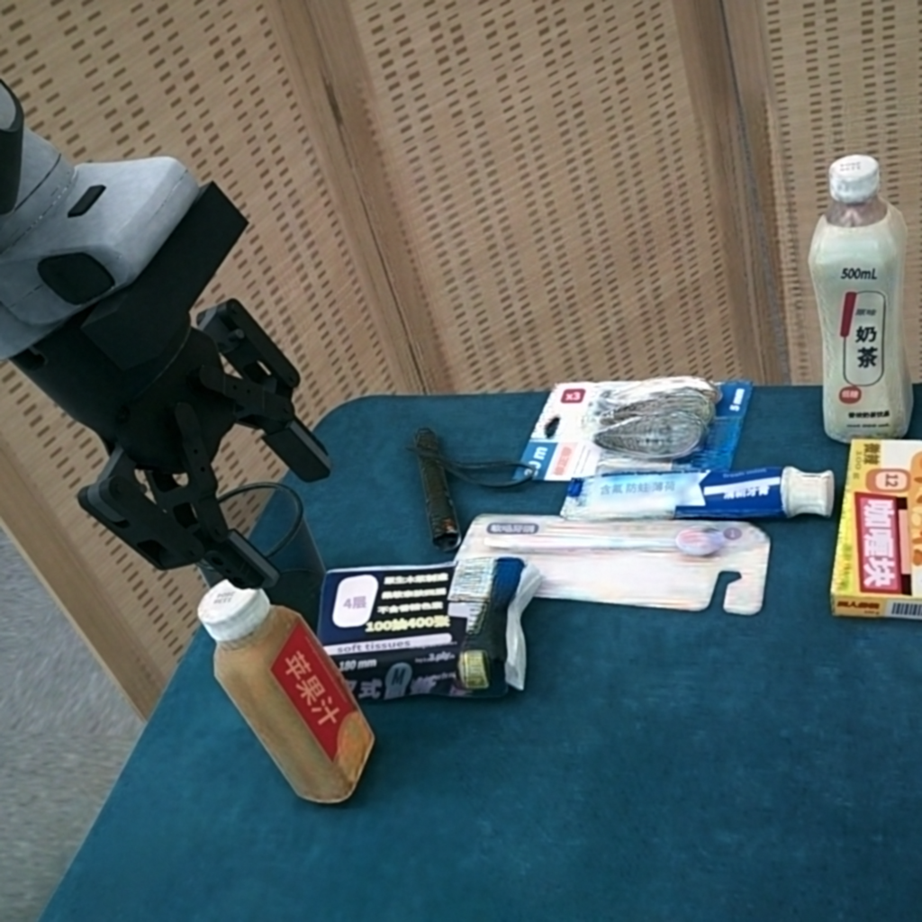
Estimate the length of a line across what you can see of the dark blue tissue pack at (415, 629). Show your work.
Actual size ≈ 14.5 cm
Edges: (316, 632), (520, 626)
Size in the image = √((520 - 316)² + (632 - 626)²) = 204 px
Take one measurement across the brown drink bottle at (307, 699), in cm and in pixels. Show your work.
Actual size ≈ 6.6 cm
Edges: (256, 735), (342, 676)
Size in the image = √((342 - 256)² + (735 - 676)²) = 104 px
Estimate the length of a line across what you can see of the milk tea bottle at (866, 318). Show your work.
Actual size ≈ 6.2 cm
Edges: (820, 320), (902, 317)
Size in the image = √((902 - 820)² + (320 - 317)²) = 82 px
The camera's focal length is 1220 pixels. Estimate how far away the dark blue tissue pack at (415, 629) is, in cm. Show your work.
Depth = focal length · actual size / size in the image = 1220 · 14.5 / 204 = 86.7 cm
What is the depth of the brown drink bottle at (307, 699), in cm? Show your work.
Depth = focal length · actual size / size in the image = 1220 · 6.6 / 104 = 77.4 cm
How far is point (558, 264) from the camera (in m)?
1.48
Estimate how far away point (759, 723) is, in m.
0.76
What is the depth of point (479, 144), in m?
1.34
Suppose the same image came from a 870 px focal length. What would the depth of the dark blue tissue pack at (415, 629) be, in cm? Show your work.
Depth = focal length · actual size / size in the image = 870 · 14.5 / 204 = 61.8 cm
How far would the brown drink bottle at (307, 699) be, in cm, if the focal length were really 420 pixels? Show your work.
Depth = focal length · actual size / size in the image = 420 · 6.6 / 104 = 26.7 cm
